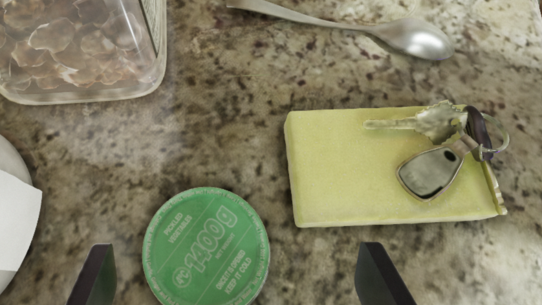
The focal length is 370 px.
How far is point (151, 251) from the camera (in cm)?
20.2
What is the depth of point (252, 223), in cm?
20.7
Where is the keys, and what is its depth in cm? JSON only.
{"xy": [443, 165], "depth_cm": 20.4}
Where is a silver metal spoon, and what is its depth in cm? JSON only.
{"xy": [415, 39], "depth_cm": 25.8}
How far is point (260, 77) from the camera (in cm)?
26.4
